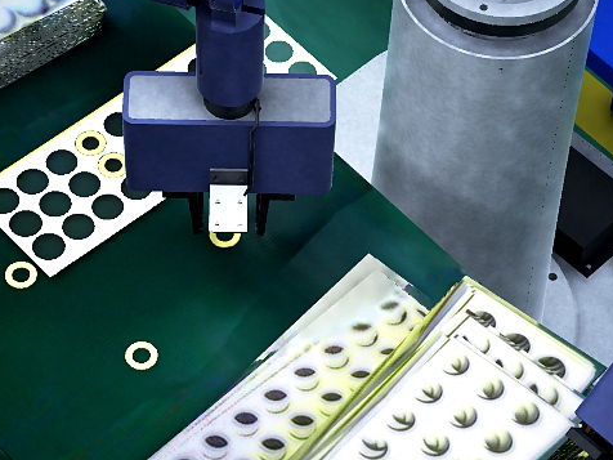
Prompt: Find the distance between the white punched card @ <330, 445> and the camera.
Response: 1.55 metres

Prompt: Depth to the spot at <524, 61>, please.
Response: 1.82 metres

Prompt: How far off is the spot at <430, 67> from whoever took this picture?
Response: 1.86 metres

Prompt: 4 metres: is the spot at <32, 366> farther than that from the camera? Answer yes or no.
Response: No

Prompt: For this image, determine the depth of the spot at <182, 442>.
Response: 1.68 metres

